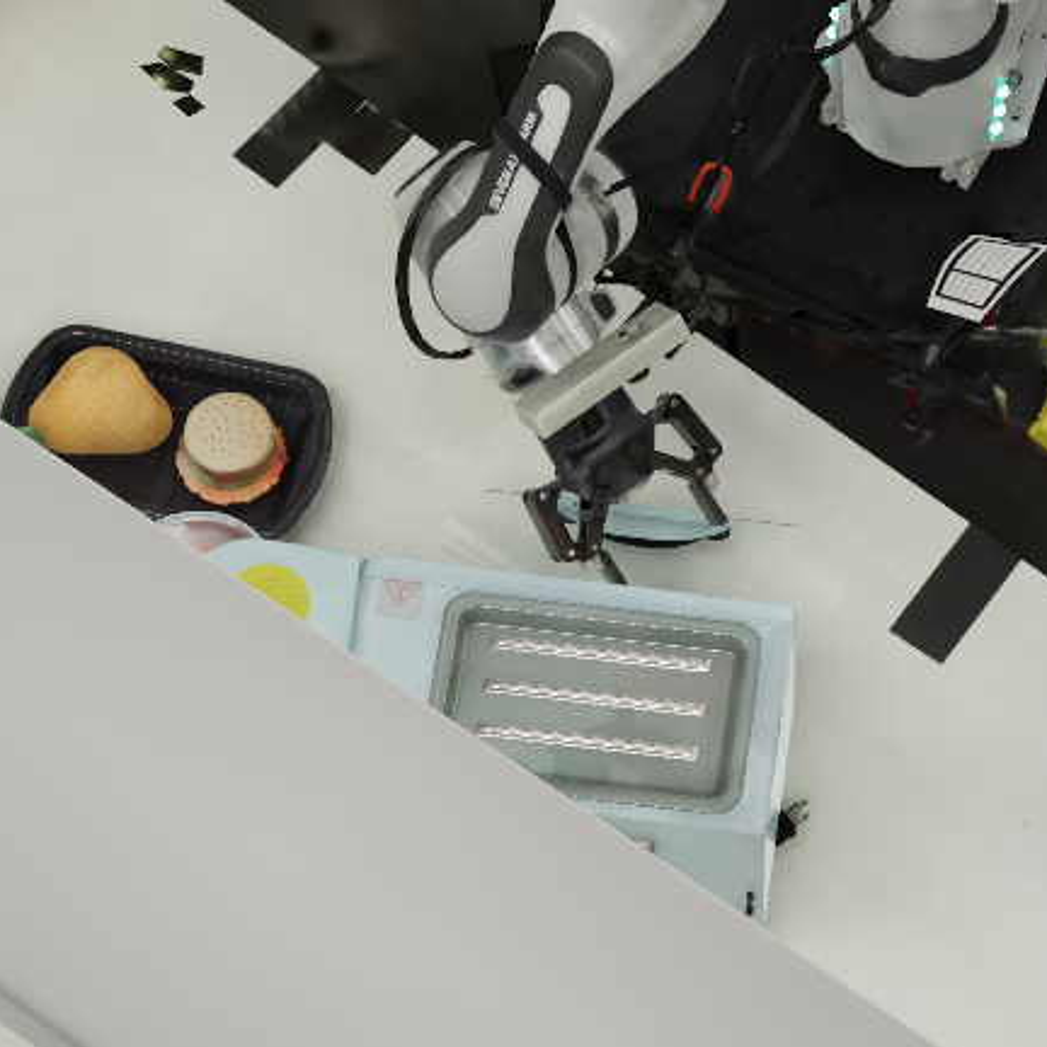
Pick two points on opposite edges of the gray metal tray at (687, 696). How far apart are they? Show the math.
Actual size ≈ 23.0 cm
Opposite edges: (431, 684), (751, 721)
Size in the image = √((751 - 431)² + (721 - 684)²) = 322 px
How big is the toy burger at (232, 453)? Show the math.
Actual size ≈ 8.6 cm
Opposite edges: (232, 392), (232, 503)
Size in the image = 503 - 392 = 111 px
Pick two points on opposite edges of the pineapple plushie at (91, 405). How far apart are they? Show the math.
Actual size ≈ 9.4 cm
Opposite edges: (53, 380), (154, 448)
Size in the image = √((154 - 53)² + (448 - 380)²) = 122 px
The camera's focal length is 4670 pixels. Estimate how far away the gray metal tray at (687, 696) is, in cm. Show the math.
Depth = focal length × actual size / size in the image = 4670 × 23.0 / 322 = 333.6 cm
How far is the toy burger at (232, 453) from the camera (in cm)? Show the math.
Depth = focal length × actual size / size in the image = 4670 × 8.6 / 111 = 361.8 cm
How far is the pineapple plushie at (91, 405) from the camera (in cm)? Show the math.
Depth = focal length × actual size / size in the image = 4670 × 9.4 / 122 = 359.8 cm
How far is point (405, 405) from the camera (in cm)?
366.6
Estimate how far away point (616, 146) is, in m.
3.83
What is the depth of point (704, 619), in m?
3.36
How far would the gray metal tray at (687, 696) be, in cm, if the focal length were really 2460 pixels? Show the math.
Depth = focal length × actual size / size in the image = 2460 × 23.0 / 322 = 175.7 cm
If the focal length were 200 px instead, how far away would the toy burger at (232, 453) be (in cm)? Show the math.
Depth = focal length × actual size / size in the image = 200 × 8.6 / 111 = 15.5 cm
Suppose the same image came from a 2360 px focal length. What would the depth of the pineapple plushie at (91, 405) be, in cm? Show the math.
Depth = focal length × actual size / size in the image = 2360 × 9.4 / 122 = 181.8 cm
